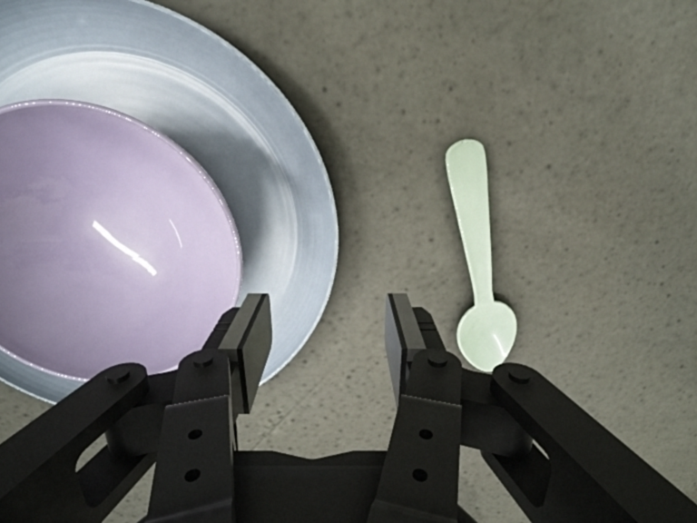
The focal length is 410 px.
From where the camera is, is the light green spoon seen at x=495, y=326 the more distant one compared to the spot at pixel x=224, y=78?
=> yes
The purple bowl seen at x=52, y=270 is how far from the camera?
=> I'd say 8.8 inches.
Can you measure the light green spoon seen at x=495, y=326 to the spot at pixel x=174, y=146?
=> It's about 8.9 inches.
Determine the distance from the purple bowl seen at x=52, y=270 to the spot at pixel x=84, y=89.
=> 3.8 inches or so.
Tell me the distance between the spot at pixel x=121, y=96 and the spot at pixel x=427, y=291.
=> 8.3 inches or so.
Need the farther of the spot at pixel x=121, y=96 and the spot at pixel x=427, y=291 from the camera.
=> My answer is the spot at pixel x=427, y=291.
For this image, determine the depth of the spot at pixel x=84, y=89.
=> It's roughly 8.3 inches from the lens.
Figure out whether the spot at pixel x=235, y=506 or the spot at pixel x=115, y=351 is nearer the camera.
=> The spot at pixel x=235, y=506 is nearer.
